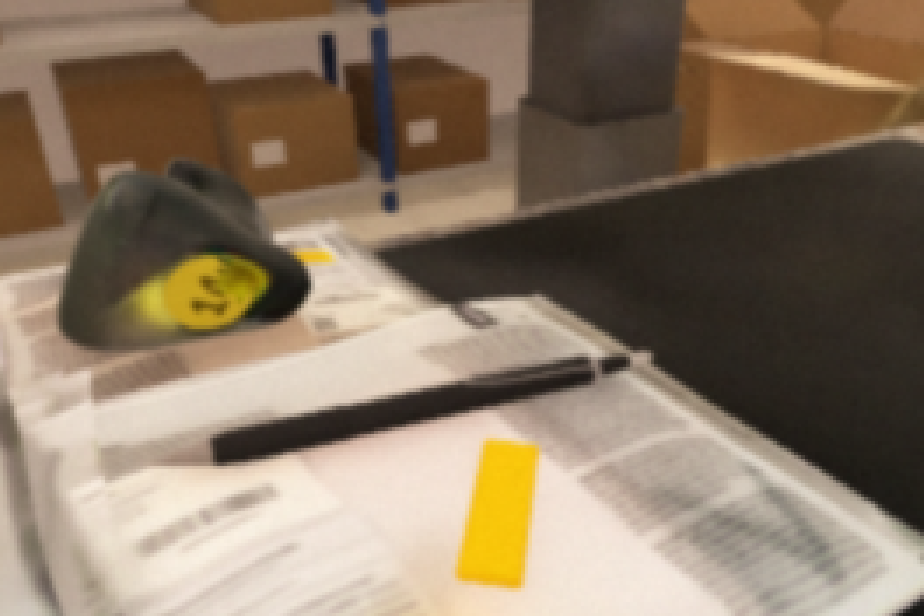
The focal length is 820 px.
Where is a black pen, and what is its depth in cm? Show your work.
Location: (400, 414)
Edges: (154, 465), (647, 353)
Size in the image = √((647 − 154)² + (465 − 353)²) = 506 px
Physical size ≈ 14.8 cm
Distance from the camera = focal length × physical size ÷ size in the image = 820 × 14.8 ÷ 506 = 24.0 cm
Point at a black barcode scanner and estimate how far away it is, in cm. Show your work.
Location: (225, 267)
Edges: (160, 175), (191, 342)
Size in the image = √((191 − 160)² + (342 − 175)²) = 170 px
Physical size ≈ 6.1 cm
Distance from the camera = focal length × physical size ÷ size in the image = 820 × 6.1 ÷ 170 = 29.4 cm
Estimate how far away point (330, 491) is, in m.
0.203
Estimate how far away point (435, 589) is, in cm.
17.8
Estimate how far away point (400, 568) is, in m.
0.182
